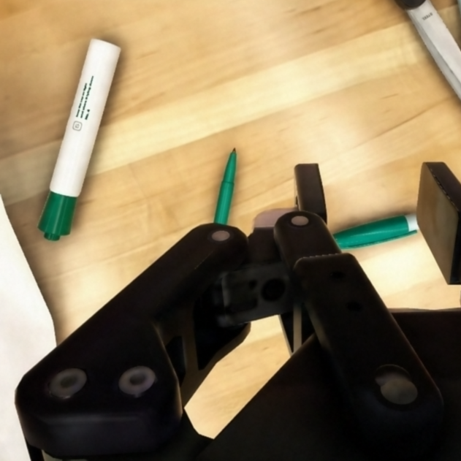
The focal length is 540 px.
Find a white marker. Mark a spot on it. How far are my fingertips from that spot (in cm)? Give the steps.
Where the fingertips would meet: at (367, 188), depth ≈ 17.2 cm
White marker: at (78, 155), depth ≈ 31.2 cm
Ahead = object depth − fingertip depth = 31.2 − 17.2 = 14.0 cm
Right of the fingertips ≈ -14.4 cm
Down from the fingertips ≈ -1.7 cm
Total distance = √(ahead² + right² + down²) = √(14.0² + (-14.4)² + (-1.7)²) = 20.2 cm
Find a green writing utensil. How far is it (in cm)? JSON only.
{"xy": [223, 194], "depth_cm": 32.4}
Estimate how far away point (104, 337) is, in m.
0.089
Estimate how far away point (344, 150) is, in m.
0.334
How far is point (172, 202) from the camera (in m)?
0.331
